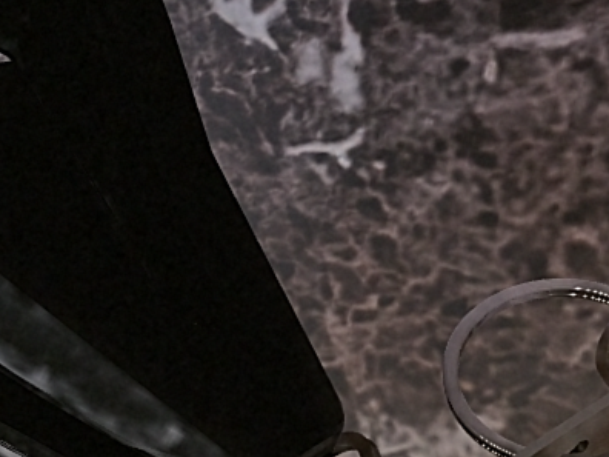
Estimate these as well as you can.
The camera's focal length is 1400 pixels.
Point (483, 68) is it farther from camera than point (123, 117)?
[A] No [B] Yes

B

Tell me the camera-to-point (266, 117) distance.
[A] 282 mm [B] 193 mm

A

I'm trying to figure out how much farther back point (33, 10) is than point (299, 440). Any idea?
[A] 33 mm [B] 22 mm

A

